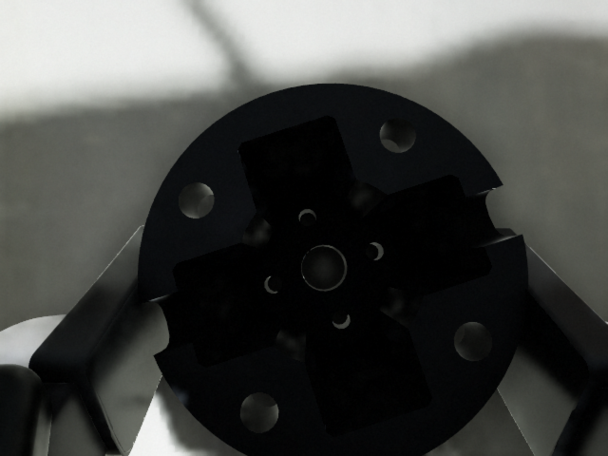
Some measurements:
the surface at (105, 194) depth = 10.1 cm
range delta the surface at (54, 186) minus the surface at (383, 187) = 4.2 cm
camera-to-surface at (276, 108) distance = 6.1 cm
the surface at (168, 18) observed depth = 10.6 cm
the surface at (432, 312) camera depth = 5.7 cm
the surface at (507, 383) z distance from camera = 6.3 cm
